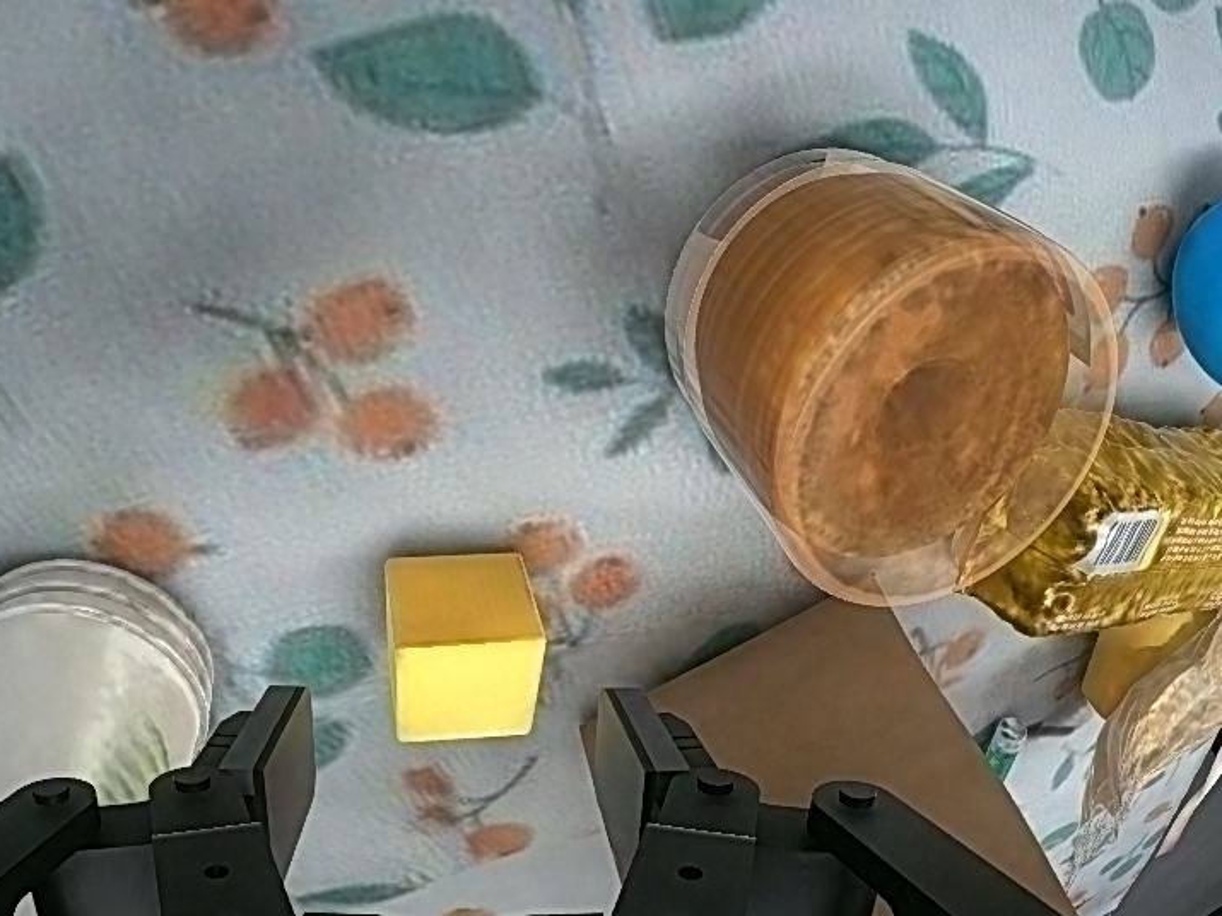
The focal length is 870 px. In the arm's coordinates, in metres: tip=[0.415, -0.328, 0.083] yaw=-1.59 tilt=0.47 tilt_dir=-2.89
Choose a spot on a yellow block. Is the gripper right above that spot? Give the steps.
Yellow block: pixel (458, 650)
Spot straight below the gripper: (412, 486)
Offset right in the picture ~ 0.006 m
Offset up in the picture ~ -0.022 m
Picture right, in the arm's axes = (cos(yaw), sin(yaw)) = (cos(-1.59), sin(-1.59)) = (-0.019, -1.000)
Picture up, in the arm's axes = (-sin(yaw), cos(yaw)) = (1.000, -0.019)
Move = offset right * picture right + offset up * picture up = 0.006 * (-0.019, -1.000) + (-0.022) * (1.000, -0.019) = (-0.022, -0.006) m
New position = tip + move = (0.415, -0.328) + (-0.022, -0.006) = (0.393, -0.334) m
Distance to move = sqrt((-0.022)**2 + (-0.006)**2) = 0.023 m
Lined up (within 0.02 m)? 0.023 >= 0.02, so no
